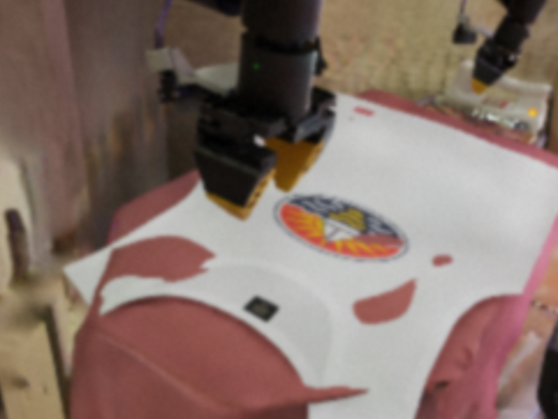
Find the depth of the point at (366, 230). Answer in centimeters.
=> ~80.1 cm
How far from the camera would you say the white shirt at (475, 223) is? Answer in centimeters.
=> ~83.6 cm
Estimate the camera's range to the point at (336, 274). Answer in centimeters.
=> ~70.9 cm
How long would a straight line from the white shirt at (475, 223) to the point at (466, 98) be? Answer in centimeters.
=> ~49.0 cm
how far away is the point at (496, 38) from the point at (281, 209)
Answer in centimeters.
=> ~56.9 cm
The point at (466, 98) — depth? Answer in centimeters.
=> ~124.0 cm
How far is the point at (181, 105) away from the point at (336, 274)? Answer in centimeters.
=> ~28.5 cm
